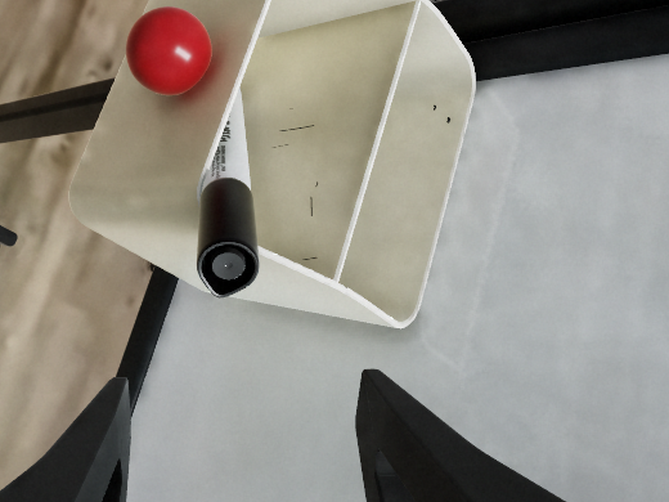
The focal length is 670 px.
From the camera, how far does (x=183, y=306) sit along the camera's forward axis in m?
0.341

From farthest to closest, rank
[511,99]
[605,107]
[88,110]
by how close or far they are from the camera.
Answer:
[88,110] > [511,99] > [605,107]

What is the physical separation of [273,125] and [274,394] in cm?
11.4

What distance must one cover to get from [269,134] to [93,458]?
8.01 inches

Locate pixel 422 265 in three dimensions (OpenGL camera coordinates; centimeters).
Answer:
(3.2, -0.6, -27.5)

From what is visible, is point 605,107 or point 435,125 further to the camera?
point 435,125

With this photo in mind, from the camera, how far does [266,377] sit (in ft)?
0.971

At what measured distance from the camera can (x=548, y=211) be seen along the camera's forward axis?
0.262 metres

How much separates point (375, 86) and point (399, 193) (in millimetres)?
54

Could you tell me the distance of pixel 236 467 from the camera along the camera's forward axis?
285 mm

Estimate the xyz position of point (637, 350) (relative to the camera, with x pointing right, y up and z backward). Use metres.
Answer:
(0.090, -0.030, -0.229)

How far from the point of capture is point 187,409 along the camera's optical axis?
0.312 m

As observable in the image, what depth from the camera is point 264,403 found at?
29.1 cm

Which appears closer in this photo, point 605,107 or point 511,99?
point 605,107

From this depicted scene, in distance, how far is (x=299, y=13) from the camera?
286 millimetres

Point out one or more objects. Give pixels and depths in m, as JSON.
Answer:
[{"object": "cream holder box", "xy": [346, 86], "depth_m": 0.265}]

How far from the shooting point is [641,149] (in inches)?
10.03

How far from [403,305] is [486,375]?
1.60 inches
